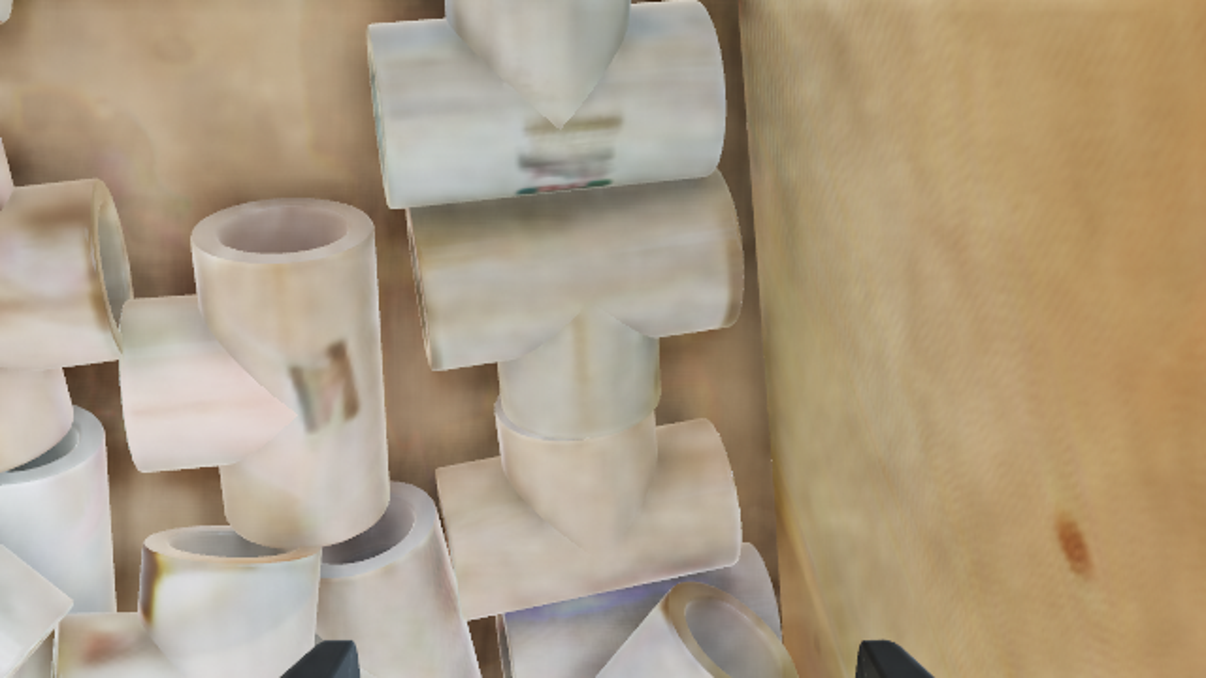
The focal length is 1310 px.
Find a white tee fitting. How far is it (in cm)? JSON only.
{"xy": [553, 106], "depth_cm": 22.8}
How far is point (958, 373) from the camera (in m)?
0.193
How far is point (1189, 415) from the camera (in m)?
0.135
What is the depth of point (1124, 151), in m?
0.137
